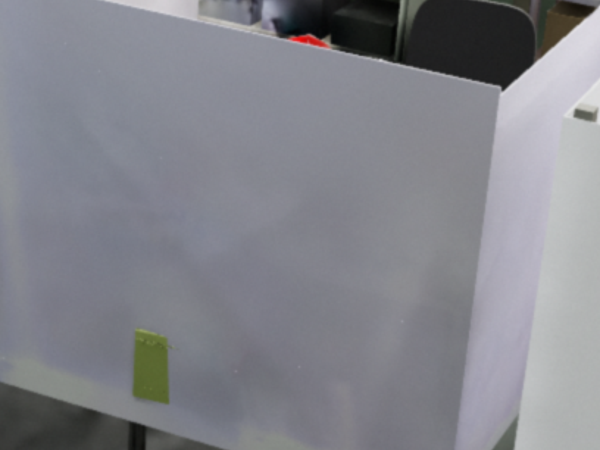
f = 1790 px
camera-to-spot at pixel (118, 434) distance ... 18.3 feet
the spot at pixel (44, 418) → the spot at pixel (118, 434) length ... 0.8 feet
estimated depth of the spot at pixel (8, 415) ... 18.5 feet
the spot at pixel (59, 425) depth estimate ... 18.4 feet
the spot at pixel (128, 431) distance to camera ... 18.4 feet
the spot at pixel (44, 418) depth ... 18.5 feet
